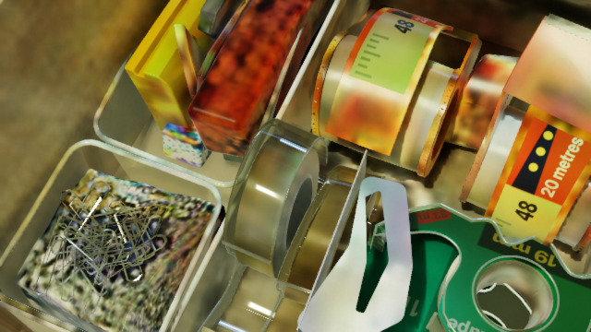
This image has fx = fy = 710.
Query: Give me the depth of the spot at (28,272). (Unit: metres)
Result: ~0.296 m.
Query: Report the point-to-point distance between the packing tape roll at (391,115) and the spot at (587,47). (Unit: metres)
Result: ~0.078 m.
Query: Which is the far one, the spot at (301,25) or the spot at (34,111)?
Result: The spot at (301,25).
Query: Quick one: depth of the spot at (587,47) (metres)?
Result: ~0.259 m.
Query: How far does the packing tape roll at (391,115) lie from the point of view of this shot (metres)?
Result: ~0.291 m.
